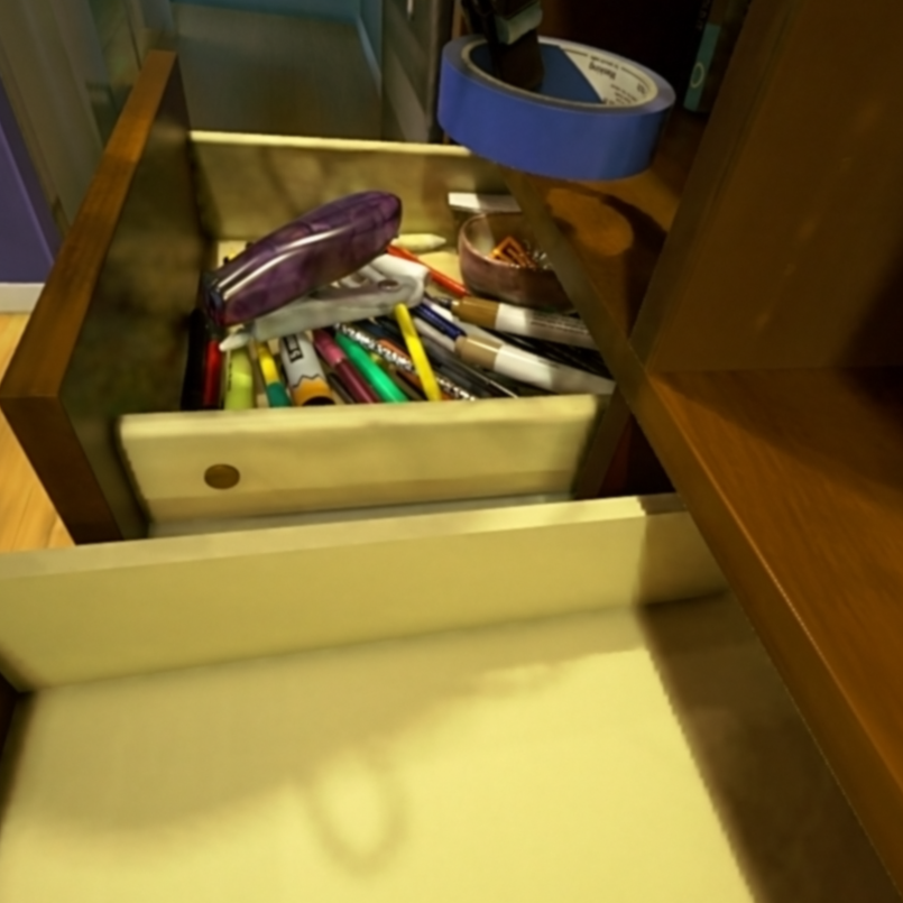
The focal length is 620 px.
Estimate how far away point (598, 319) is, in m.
0.253
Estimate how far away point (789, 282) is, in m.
0.202
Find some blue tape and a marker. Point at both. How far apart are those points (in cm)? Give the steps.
Blue tape: at (623, 98), depth: about 28.0 cm
Marker: at (487, 349), depth: about 36.6 cm
Gap in the image plane: about 11.5 cm
Depth gap = 36.6 - 28.0 = 8.6 cm
Straight-line distance = sqrt(gap in the image plane^2 + depth gap^2) = sqrt(11.5^2 + 8.6^2) = 14.4 cm
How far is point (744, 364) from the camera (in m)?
0.225
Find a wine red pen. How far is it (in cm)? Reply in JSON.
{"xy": [351, 376], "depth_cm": 35.2}
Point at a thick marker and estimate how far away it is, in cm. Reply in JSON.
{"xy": [294, 359], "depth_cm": 34.2}
